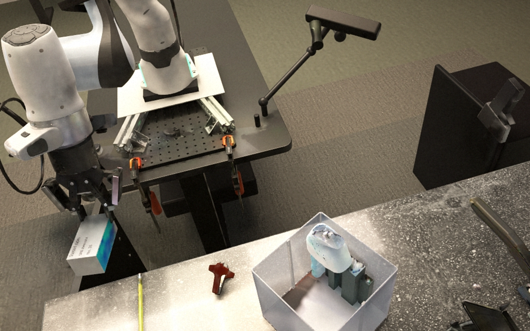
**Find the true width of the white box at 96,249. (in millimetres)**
66

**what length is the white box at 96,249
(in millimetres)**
118

